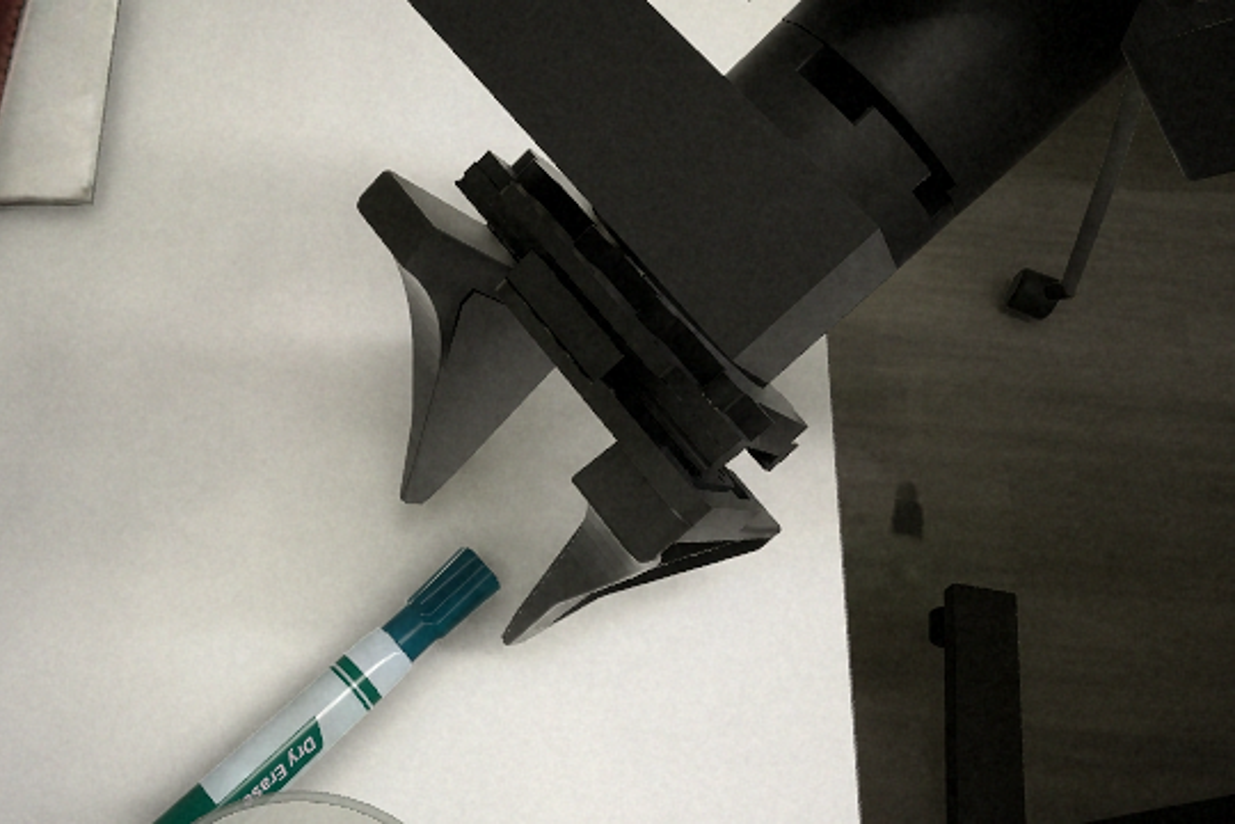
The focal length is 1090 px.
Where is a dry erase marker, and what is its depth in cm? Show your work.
Position in the image: (291, 754)
Opposite edges: (265, 723), (306, 769)
Apparent span = √((306 - 265)² + (769 - 723)²) = 62 px
Physical span ≈ 1.7 cm
Distance = focal length × physical span / apparent span = 1090 × 1.7 / 62 = 29.9 cm
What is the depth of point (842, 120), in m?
0.212
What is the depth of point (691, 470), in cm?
20.6
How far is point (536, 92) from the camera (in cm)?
16.1
